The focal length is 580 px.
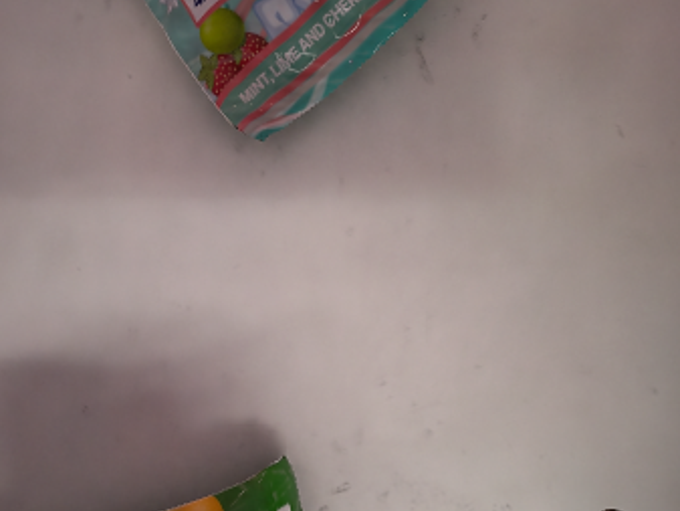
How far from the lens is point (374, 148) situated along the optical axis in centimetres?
25.4

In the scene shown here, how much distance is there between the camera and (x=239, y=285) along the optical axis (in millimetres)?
248

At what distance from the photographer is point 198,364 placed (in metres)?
0.245

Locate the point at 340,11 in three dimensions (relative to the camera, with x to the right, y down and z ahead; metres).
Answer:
(0.000, -0.094, 0.235)

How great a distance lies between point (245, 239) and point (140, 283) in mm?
49

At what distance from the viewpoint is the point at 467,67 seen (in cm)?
25.7

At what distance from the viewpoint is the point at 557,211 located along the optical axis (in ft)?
0.822

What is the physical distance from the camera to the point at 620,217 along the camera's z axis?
25.0 cm

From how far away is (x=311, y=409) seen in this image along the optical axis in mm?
243

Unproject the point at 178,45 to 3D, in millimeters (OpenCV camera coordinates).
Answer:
(-66, -84, 243)

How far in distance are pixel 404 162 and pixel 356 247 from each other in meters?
0.042

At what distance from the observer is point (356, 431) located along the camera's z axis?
242mm

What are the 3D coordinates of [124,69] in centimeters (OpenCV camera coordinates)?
(-9.3, -7.9, 25.8)

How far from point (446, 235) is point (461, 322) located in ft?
0.122

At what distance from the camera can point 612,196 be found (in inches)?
9.89

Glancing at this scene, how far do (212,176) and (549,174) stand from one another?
14.3 centimetres

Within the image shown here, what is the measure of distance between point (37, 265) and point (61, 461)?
0.084 meters

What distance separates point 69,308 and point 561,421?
0.214 meters
